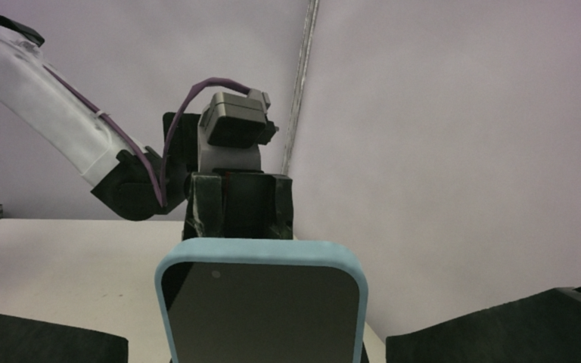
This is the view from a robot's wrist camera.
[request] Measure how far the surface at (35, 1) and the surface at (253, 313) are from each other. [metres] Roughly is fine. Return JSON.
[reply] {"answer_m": 0.83}
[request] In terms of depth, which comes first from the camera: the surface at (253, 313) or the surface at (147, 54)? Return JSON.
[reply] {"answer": "surface at (253, 313)"}
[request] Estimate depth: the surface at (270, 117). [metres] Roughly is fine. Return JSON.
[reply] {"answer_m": 0.77}
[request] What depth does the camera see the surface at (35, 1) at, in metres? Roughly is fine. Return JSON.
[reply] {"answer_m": 0.51}
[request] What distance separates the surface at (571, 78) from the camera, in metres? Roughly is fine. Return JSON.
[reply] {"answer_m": 0.22}
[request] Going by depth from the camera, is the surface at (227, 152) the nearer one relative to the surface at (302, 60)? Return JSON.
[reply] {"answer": true}
